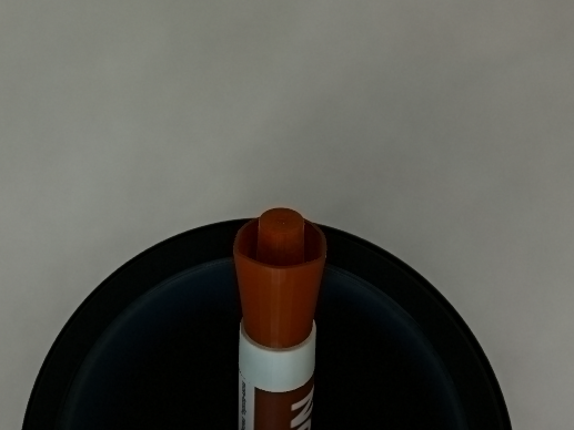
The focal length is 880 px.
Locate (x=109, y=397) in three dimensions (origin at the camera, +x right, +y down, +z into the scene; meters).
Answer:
(-0.043, 0.044, 0.214)

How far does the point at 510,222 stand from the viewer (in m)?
0.286

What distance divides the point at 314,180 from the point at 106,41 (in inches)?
3.68

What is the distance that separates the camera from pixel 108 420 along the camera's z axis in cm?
21.8

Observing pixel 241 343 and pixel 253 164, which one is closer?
pixel 241 343

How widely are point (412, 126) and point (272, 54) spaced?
56 mm

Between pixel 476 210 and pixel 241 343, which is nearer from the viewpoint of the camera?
pixel 241 343

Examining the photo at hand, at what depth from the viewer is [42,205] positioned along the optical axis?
0.303m

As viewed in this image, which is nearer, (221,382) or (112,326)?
(112,326)

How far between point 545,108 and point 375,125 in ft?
0.184

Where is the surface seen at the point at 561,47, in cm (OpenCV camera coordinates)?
(9.3, -5.7, 29.9)

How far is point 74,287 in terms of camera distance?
0.295m

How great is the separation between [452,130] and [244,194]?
73 mm

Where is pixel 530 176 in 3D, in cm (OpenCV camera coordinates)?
(7.9, -1.3, 28.9)

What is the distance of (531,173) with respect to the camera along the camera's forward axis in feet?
0.949

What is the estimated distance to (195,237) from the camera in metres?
0.195

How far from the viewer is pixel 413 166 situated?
0.963 feet

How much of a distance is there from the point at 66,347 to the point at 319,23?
16.3 centimetres

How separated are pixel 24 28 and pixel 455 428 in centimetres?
21.9

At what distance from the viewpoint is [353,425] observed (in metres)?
0.265

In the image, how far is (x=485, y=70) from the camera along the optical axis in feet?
0.982

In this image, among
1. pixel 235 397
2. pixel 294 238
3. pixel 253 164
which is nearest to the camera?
pixel 294 238

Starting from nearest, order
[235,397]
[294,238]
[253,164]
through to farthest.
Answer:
1. [294,238]
2. [235,397]
3. [253,164]
